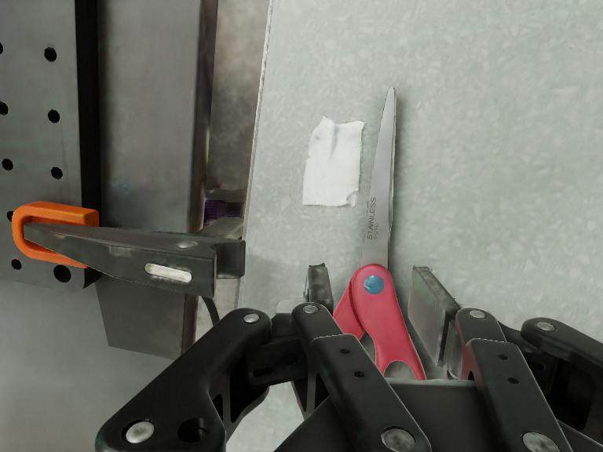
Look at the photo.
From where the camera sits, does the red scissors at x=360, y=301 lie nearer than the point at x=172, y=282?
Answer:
no
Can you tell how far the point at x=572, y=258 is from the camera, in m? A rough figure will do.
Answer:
0.18 meters
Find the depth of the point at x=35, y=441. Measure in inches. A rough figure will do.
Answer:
10 inches
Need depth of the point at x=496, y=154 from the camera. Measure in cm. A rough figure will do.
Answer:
17 centimeters
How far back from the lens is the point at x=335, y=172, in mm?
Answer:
186 millimeters
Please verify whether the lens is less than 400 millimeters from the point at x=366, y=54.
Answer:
yes
